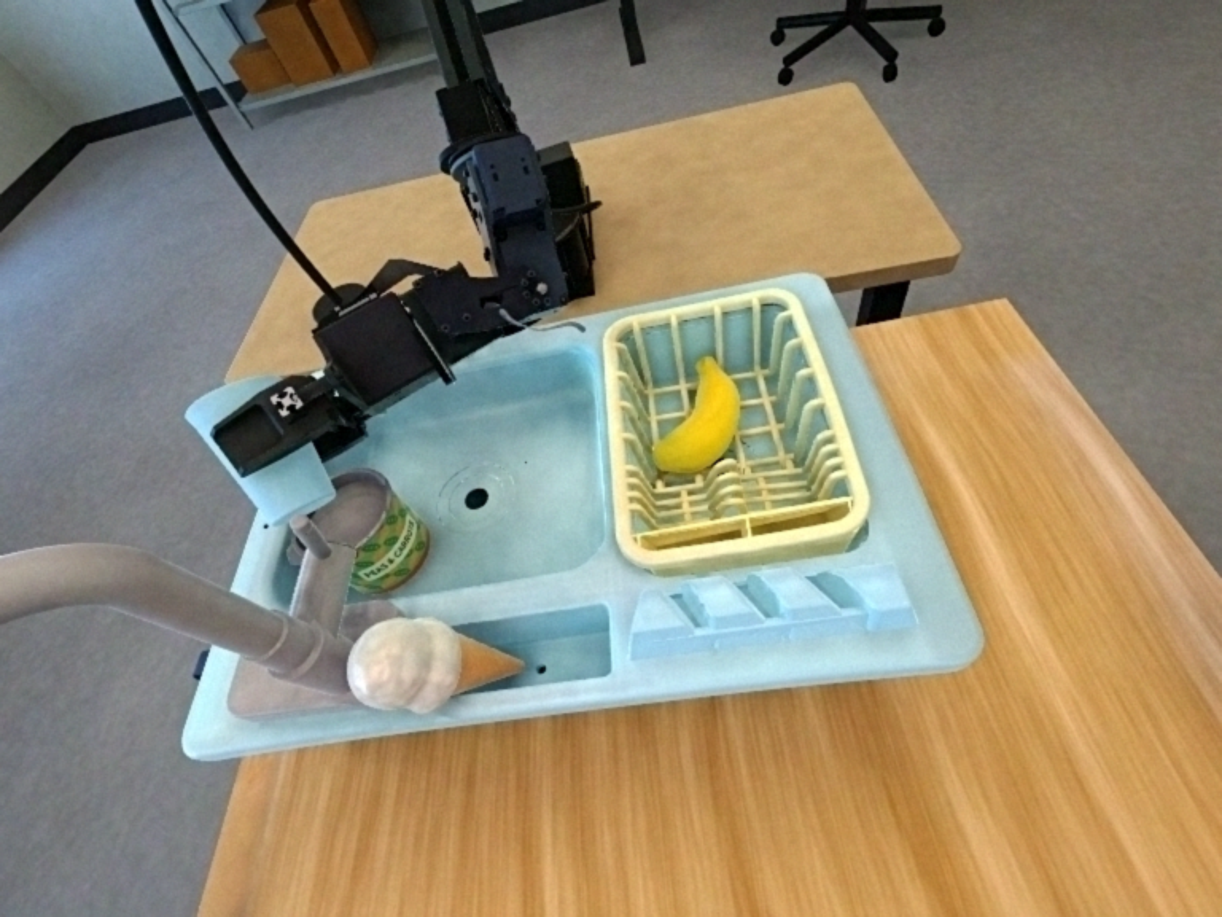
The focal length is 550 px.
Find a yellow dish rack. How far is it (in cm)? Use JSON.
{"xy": [826, 535], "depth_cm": 26.7}
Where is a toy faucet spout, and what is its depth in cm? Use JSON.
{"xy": [23, 572], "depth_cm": 15.5}
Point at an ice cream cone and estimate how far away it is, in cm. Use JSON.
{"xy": [428, 655], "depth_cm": 24.3}
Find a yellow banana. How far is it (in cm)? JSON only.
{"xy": [716, 435], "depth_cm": 34.4}
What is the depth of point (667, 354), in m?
0.403
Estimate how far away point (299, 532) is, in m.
0.244
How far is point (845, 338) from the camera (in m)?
0.344
